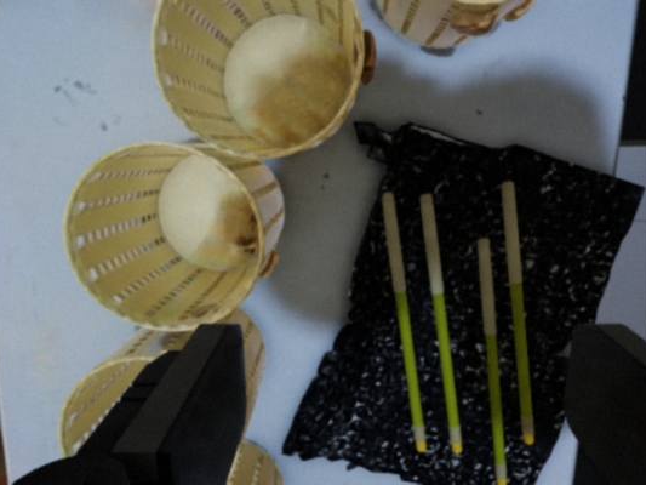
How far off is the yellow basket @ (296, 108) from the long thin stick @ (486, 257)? 14.8 centimeters
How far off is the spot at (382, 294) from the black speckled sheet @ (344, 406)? 8.2 centimeters
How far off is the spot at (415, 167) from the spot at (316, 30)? 9.8 centimeters
